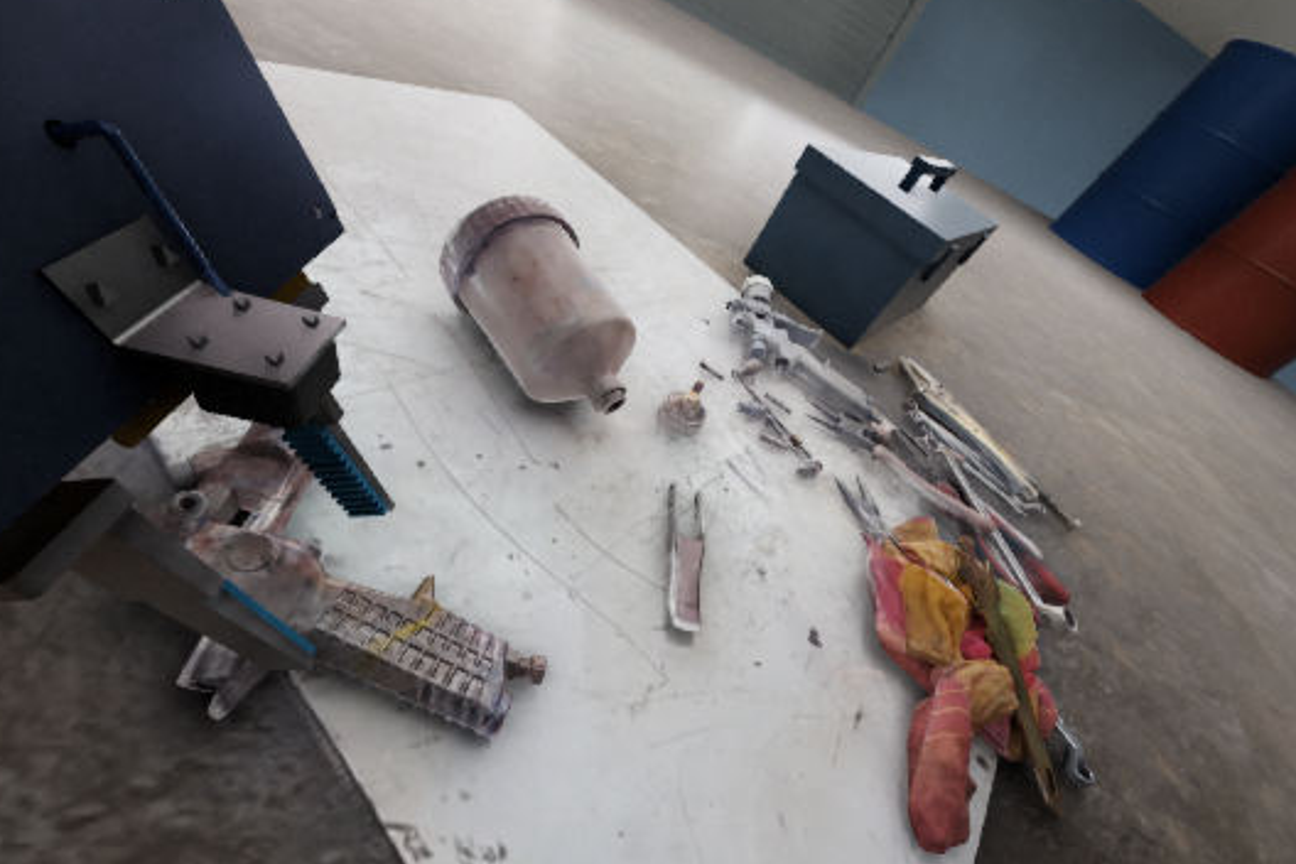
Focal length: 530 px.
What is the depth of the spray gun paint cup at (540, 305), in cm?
32.5
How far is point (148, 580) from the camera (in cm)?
13.3
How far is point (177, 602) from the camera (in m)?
0.141
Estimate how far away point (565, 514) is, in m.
0.310
